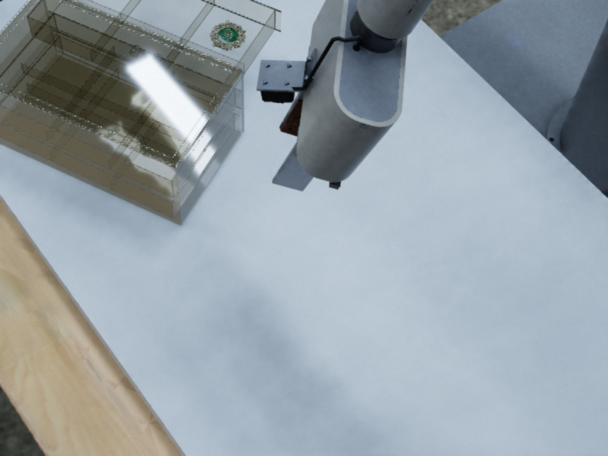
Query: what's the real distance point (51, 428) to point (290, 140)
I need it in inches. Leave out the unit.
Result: 14.9
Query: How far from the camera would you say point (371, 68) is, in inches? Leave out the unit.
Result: 27.5
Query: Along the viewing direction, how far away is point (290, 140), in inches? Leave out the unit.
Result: 43.2
